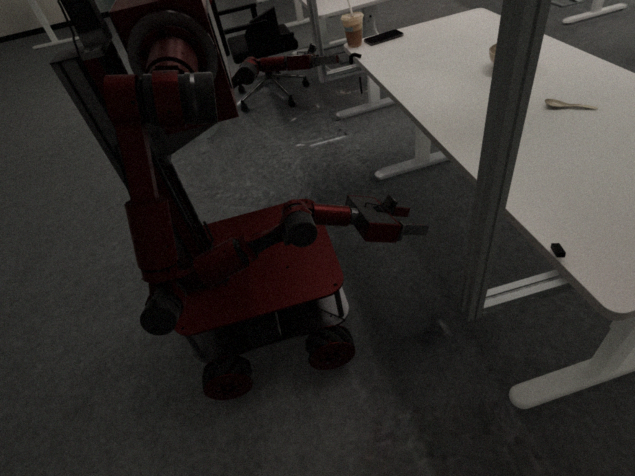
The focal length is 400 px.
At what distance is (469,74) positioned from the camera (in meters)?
1.463

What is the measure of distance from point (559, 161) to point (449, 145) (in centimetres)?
28.5

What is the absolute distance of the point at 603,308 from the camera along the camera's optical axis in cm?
73.6

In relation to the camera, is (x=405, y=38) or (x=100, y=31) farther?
(x=405, y=38)

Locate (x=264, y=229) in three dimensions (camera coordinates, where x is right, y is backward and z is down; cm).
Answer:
(-21.3, -160.8, -3.4)

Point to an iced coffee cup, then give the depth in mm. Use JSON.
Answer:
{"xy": [353, 41], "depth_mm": 1797}

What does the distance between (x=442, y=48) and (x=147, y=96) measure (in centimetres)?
141.1

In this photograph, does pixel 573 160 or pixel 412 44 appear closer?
pixel 573 160

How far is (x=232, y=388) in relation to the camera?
4.641 ft

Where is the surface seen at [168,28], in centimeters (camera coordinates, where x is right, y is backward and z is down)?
(-28.9, -77.6, -40.5)

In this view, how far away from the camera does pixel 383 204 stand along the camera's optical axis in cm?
91.9

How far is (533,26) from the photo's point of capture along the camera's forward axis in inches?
17.13

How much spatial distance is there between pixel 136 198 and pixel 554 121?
3.750 feet

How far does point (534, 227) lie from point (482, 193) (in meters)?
0.364

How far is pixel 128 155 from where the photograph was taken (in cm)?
67.5

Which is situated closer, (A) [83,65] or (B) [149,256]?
(B) [149,256]

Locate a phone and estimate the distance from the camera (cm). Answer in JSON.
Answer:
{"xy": [394, 35], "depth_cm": 181.9}

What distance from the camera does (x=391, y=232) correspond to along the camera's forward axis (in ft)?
2.810

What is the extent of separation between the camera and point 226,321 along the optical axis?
4.316 feet
